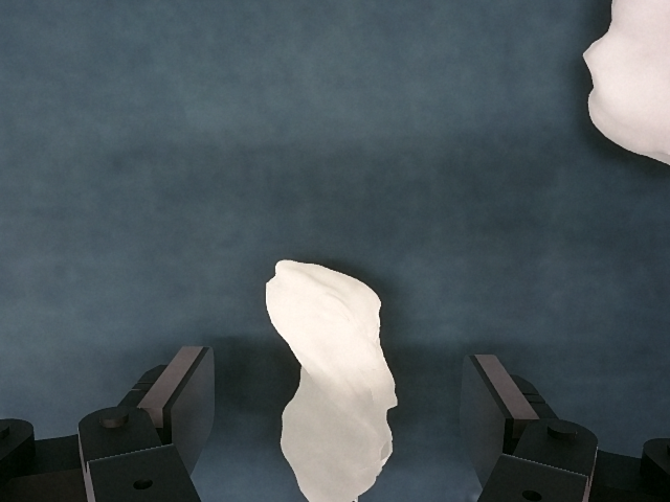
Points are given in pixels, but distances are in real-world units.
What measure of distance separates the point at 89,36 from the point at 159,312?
0.071 metres

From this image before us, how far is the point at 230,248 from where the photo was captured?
0.517 feet

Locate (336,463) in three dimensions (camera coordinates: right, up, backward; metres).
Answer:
(0.000, -0.048, -0.138)

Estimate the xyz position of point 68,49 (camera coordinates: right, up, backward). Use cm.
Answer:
(-6.5, 4.9, -14.8)

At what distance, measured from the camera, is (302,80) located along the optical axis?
14.9 centimetres

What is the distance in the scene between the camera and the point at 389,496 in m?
0.171

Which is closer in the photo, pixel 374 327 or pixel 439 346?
pixel 374 327

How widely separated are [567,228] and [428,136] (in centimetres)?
4.3

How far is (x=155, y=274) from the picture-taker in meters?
0.159

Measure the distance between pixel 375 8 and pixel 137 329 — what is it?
10.2 cm

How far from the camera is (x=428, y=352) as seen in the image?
6.41 inches

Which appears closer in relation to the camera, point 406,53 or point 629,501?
point 629,501

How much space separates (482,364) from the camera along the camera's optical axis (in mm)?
141

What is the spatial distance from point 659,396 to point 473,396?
6.2cm

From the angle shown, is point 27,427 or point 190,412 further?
point 190,412

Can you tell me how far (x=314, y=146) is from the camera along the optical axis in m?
0.152

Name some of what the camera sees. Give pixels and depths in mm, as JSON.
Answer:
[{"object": "paper scrap", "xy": [345, 448], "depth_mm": 136}]

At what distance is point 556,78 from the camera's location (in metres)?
0.149
